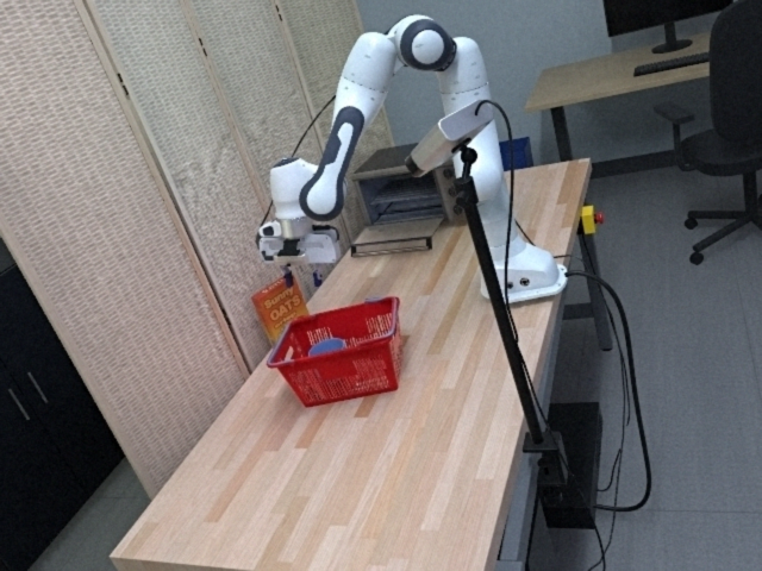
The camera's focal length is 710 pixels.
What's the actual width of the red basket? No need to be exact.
1 ft.
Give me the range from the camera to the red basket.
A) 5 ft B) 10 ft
A) 5 ft
